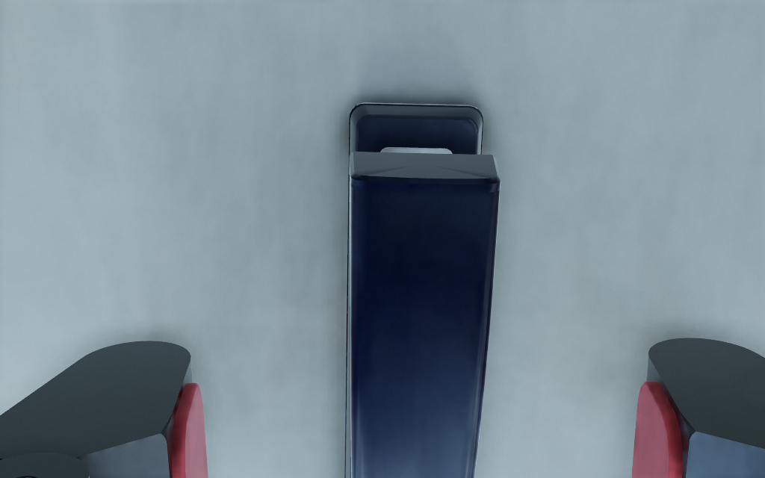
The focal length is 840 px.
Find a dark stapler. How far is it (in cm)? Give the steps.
Pixel: (420, 304)
Endpoints: (347, 290), (492, 291)
Size in pixels = √((492 − 347)² + (291 − 290)²) = 145 px
Actual size ≈ 2.7 cm
Distance = focal length × actual size / size in pixels = 840 × 2.7 / 145 = 15.6 cm
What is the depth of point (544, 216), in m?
0.21
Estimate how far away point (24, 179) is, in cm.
20.4
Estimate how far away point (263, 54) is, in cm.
19.6
